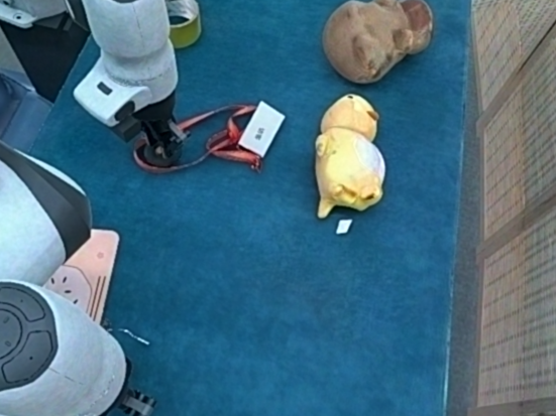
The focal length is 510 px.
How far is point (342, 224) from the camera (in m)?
0.839
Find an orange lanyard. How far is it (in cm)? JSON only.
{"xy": [263, 130], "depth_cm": 88.6}
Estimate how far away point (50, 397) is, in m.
0.345
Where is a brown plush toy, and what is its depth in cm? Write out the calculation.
Location: (386, 31)
Opposite edges: (331, 62), (422, 0)
Apparent span = sqrt((422 - 331)**2 + (62 - 0)**2) = 110 px
Actual span ~ 20.6 cm
Depth = focal length * actual span / apparent span = 510 * 20.6 / 110 = 95.5 cm
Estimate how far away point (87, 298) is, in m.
0.738
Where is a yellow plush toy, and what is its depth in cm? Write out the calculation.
Location: (347, 131)
Opposite edges: (346, 95), (352, 207)
Apparent span = sqrt((352 - 346)**2 + (207 - 95)**2) = 112 px
Actual span ~ 18.8 cm
Depth = focal length * actual span / apparent span = 510 * 18.8 / 112 = 85.6 cm
